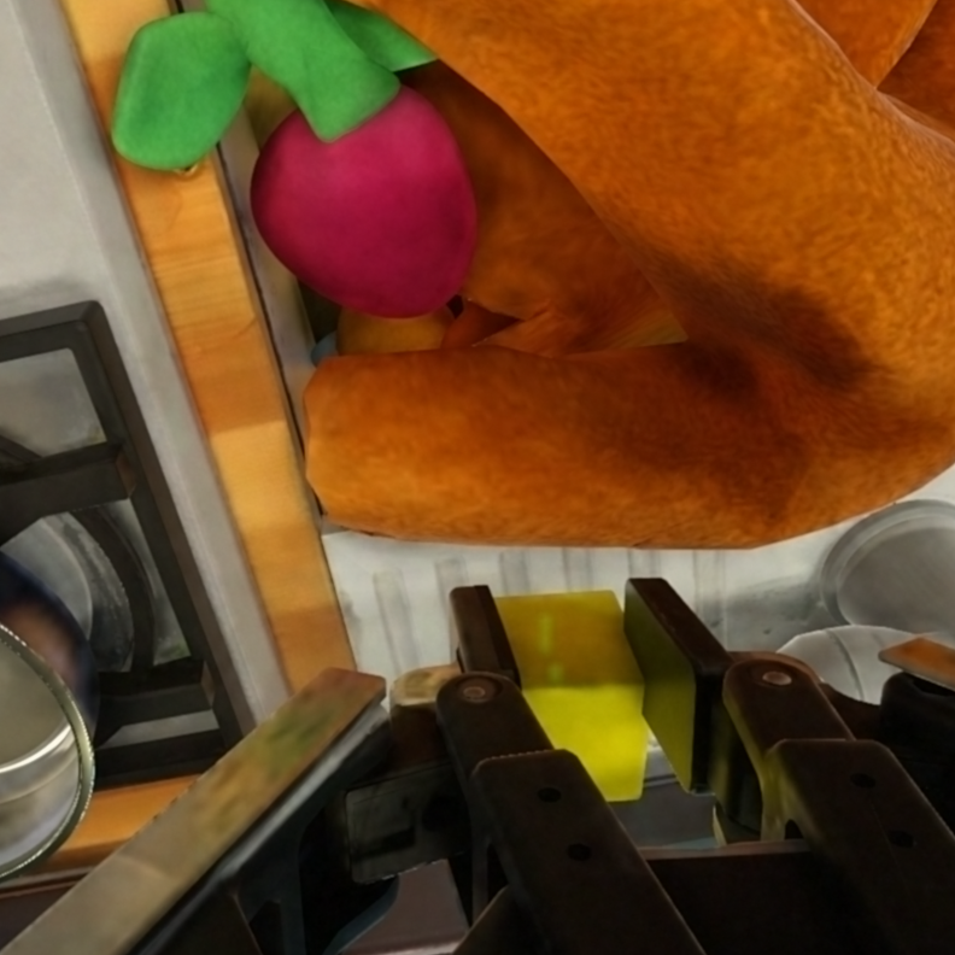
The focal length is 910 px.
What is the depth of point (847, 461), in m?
0.203
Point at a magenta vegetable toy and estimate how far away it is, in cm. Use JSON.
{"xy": [323, 189], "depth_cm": 21.3}
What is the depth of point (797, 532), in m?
0.212
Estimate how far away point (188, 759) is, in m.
0.262
